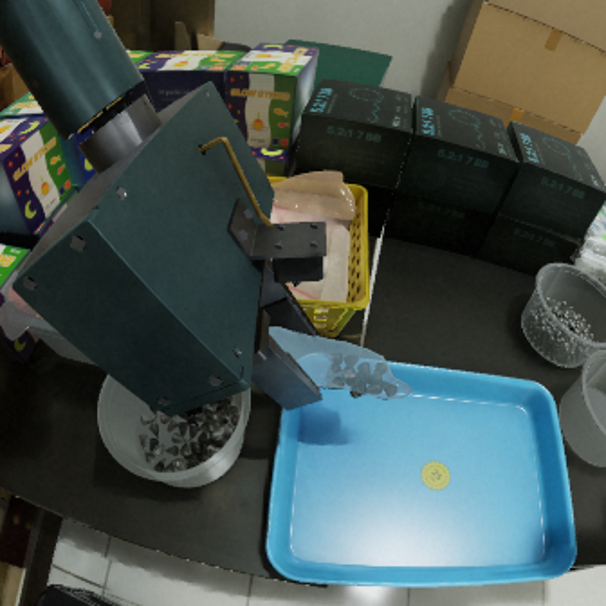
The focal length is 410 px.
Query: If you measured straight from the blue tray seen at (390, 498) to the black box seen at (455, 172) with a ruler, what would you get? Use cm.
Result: 33.5
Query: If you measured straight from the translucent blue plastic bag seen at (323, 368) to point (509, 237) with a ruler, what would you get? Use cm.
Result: 33.6
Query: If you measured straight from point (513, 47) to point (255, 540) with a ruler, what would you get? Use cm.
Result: 157.9
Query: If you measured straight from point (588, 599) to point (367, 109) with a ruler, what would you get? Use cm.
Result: 103.3
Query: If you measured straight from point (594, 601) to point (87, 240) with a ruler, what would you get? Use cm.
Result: 106.3
